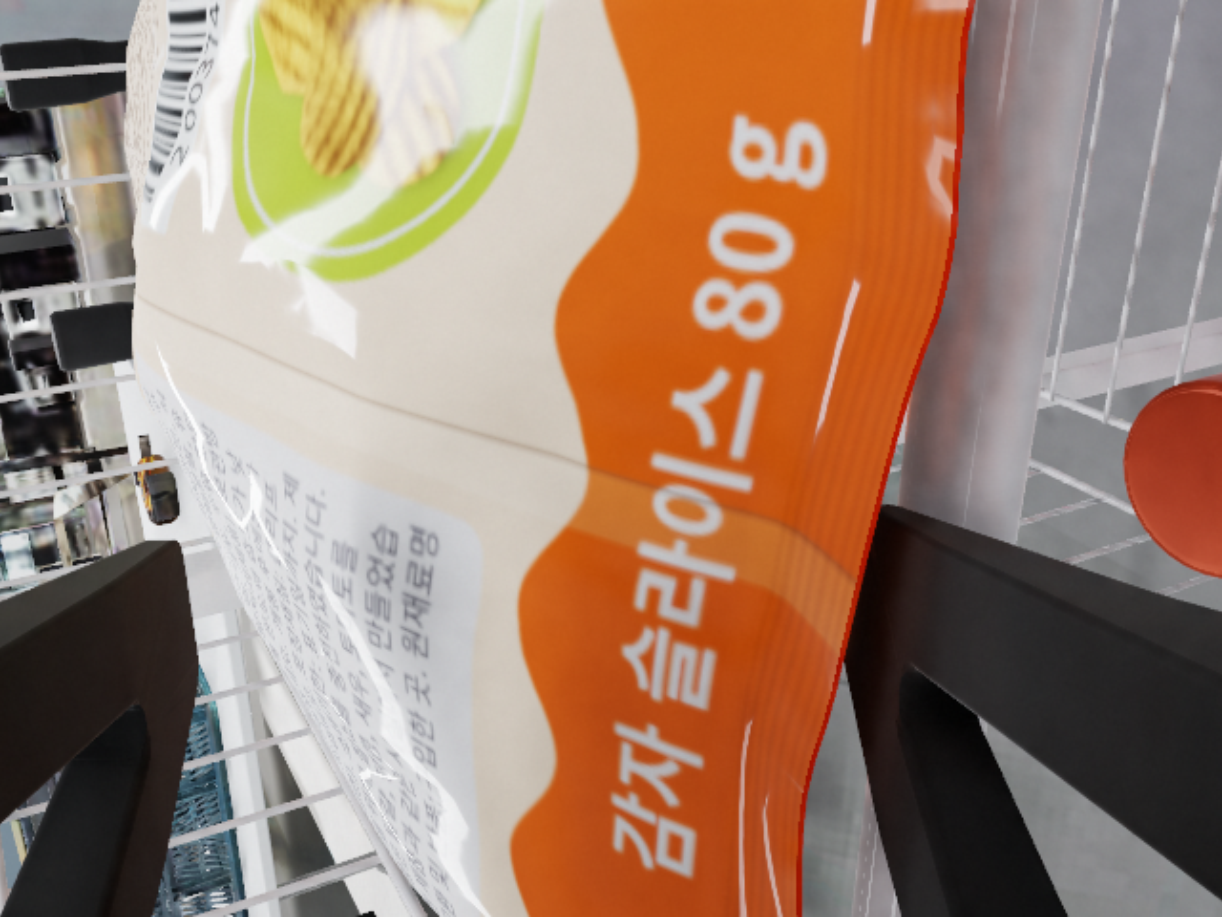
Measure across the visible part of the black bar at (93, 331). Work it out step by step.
True size ~ 7.1 cm
Opposite edges: (90, 305), (99, 366)
Size in the image = sqrt((99 - 90)**2 + (366 - 305)**2) = 62 px
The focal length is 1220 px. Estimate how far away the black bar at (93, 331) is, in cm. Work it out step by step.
Depth = focal length * true size / size in the image = 1220 * 7.1 / 62 = 139.7 cm
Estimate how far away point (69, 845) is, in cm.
8.7
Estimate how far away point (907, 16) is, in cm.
7.2
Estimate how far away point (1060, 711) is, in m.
0.066
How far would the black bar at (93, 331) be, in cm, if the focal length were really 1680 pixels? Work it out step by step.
Depth = focal length * true size / size in the image = 1680 * 7.1 / 62 = 192.4 cm
